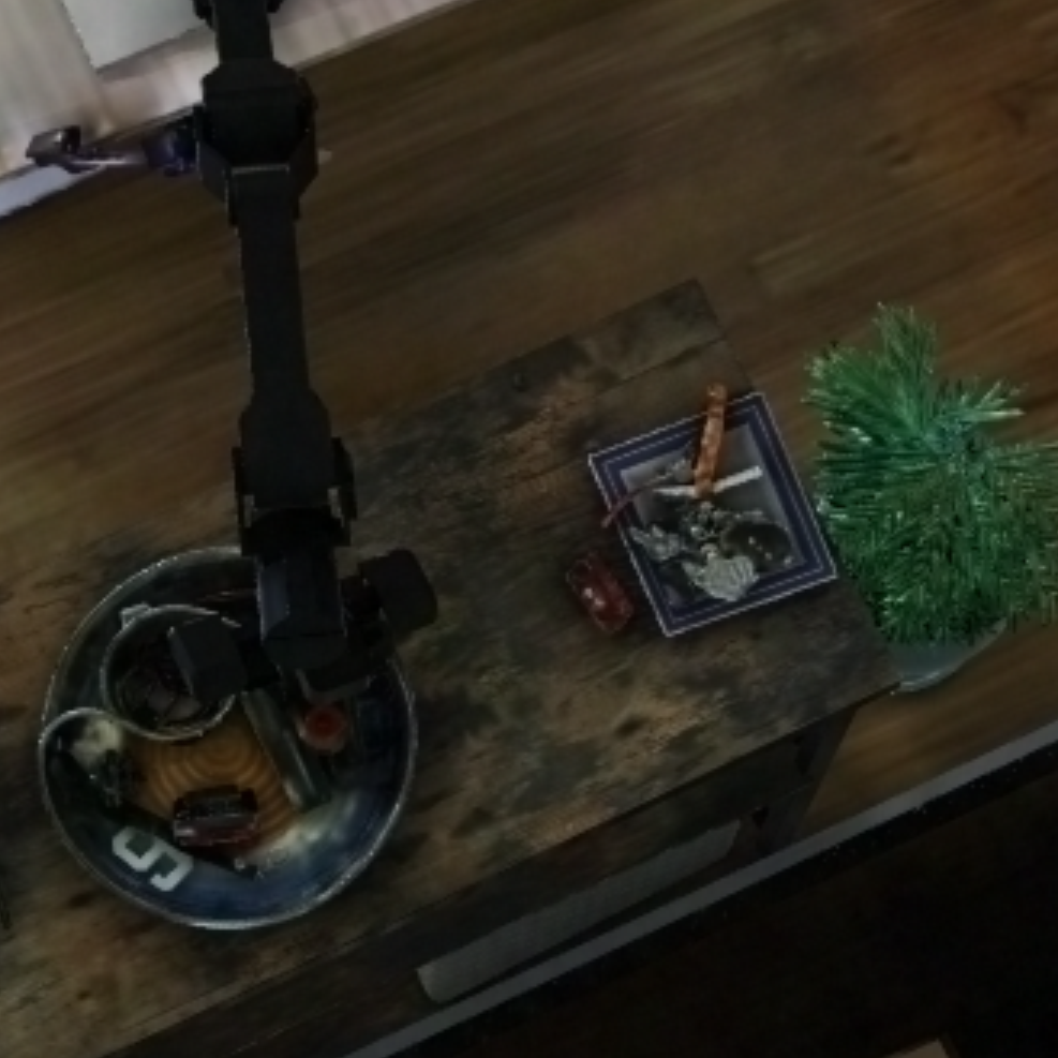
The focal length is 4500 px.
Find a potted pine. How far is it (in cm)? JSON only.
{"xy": [940, 583], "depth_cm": 371.0}
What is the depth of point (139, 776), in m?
3.283
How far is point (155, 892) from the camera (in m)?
3.263
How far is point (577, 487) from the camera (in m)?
3.385
